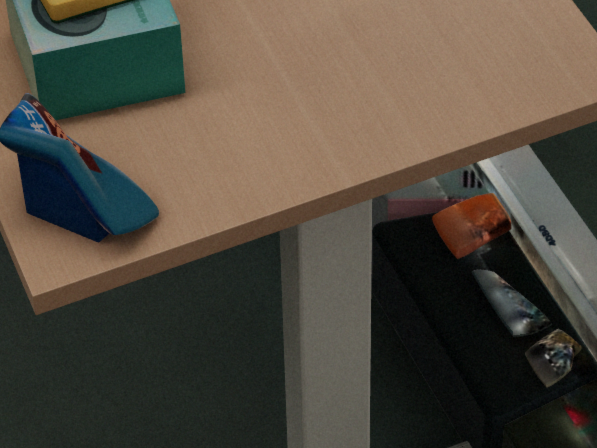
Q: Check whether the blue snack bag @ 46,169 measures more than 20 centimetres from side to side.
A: no
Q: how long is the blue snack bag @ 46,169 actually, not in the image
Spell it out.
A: fifteen centimetres
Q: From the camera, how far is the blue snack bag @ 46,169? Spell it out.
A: one hundred ninety-three centimetres
